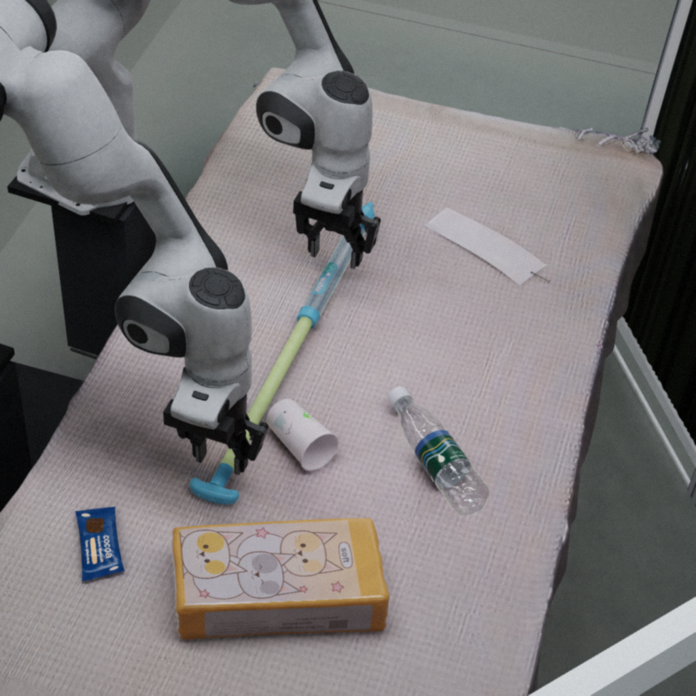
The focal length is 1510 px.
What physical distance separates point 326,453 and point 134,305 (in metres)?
0.423

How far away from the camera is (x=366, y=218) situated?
2.351 metres

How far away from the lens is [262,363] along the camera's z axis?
232.1 cm

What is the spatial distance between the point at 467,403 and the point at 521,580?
329 mm

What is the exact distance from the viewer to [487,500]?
2156mm

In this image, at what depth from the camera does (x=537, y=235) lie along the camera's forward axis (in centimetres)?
256.2

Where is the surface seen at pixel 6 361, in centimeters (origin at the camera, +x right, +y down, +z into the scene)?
(-52.0, 2.1, 229.3)

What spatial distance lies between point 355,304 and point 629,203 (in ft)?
1.822

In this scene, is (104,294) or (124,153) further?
(104,294)

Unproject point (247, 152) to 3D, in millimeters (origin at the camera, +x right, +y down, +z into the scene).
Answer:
(-180, -348, 2680)

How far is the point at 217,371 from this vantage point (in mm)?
1935

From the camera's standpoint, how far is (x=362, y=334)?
7.796ft

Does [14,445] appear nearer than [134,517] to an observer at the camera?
No

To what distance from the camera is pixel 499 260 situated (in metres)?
2.505

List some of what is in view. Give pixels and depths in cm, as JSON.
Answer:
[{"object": "blue snack packet", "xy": [105, 546], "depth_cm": 204.4}, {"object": "white paper cup", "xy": [315, 444], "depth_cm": 220.5}, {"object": "orange tissue pack", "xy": [267, 589], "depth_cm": 194.3}, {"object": "toy water gun", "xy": [325, 289], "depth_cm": 240.0}, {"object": "white paper tag", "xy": [477, 241], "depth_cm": 253.6}, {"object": "clear plastic bottle", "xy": [450, 478], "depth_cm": 211.4}]

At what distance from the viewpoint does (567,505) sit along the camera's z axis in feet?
7.082

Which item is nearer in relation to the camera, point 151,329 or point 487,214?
point 151,329

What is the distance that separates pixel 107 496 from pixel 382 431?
41.6cm
